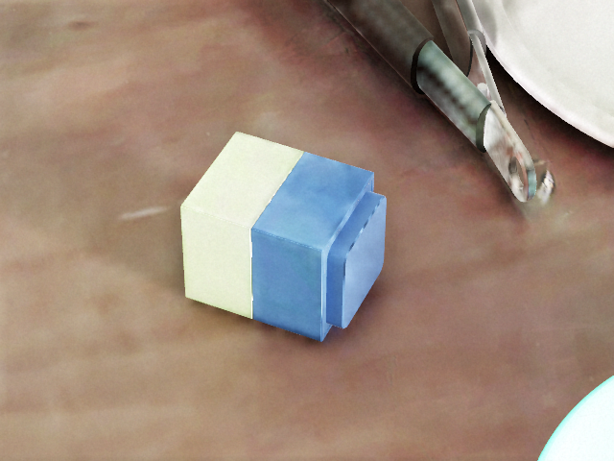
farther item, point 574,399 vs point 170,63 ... Point 170,63.
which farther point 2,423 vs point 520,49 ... Point 520,49.
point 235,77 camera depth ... 0.557 m.
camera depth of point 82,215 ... 0.513 m.
